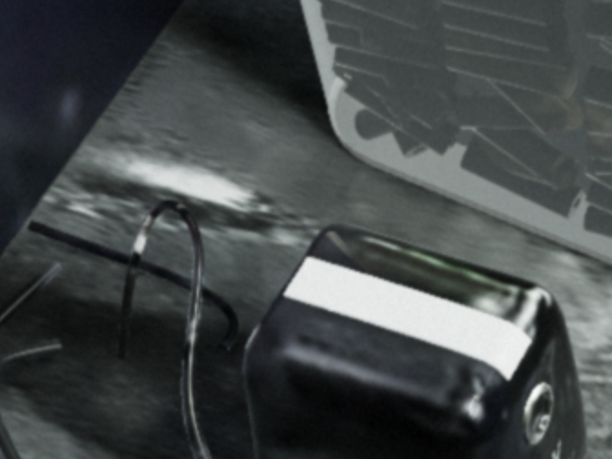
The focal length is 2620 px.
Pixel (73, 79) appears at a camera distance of one hundred nine centimetres.
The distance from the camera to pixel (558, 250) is one hundred four centimetres.
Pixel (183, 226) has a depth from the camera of one hundred seven centimetres.
